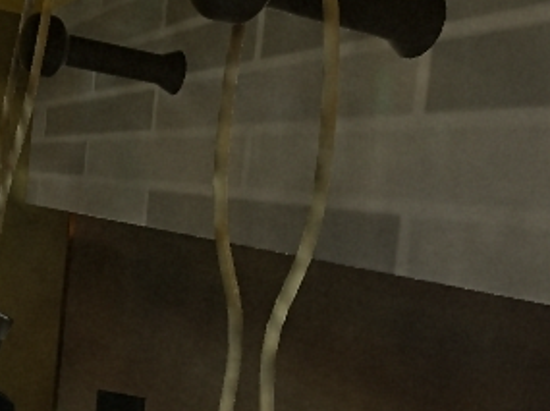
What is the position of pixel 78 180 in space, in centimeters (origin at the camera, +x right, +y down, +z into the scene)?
(-8.0, -1.0, 27.4)

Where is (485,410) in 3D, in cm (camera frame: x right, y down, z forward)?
(4.3, 4.3, 14.7)

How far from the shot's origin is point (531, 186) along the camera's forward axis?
11.7 centimetres

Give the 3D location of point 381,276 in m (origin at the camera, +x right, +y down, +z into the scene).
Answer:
(0.026, 0.018, 0.173)

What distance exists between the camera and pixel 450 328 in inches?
6.14

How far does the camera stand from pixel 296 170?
0.539ft

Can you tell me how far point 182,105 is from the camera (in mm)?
210

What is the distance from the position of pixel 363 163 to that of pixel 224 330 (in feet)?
0.326

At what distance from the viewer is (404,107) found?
139 millimetres

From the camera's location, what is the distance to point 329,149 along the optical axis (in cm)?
10.9

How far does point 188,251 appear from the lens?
24.8 centimetres

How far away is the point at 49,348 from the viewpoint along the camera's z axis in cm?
34.0

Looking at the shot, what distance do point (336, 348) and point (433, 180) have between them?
0.068 metres

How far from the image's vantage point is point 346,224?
149 mm
